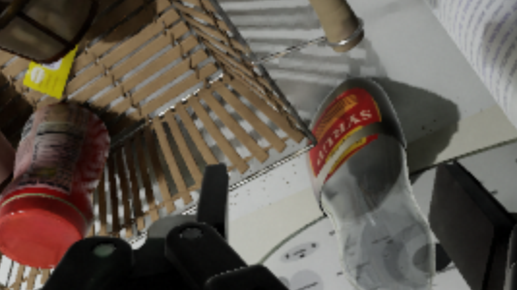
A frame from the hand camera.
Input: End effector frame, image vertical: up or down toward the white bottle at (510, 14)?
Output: up
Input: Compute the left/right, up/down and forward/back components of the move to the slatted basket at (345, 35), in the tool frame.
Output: 1.3 inches to the right, 0.7 inches up, 5.7 inches forward
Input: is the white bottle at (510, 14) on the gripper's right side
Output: yes
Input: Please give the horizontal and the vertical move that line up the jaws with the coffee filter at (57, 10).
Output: 5.3 inches to the left, 1.0 inches up
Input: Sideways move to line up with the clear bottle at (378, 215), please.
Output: 2.7 inches to the right
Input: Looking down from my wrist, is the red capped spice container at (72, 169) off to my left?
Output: yes
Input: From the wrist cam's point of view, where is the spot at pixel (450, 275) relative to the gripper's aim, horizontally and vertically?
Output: 6.3 inches to the right, 8.0 inches down
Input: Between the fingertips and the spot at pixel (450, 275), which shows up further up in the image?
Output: the fingertips
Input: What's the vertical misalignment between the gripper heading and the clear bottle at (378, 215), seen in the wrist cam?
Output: 4.0 inches down
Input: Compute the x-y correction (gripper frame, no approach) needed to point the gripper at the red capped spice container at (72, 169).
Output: 5.8 inches to the left, 3.7 inches down
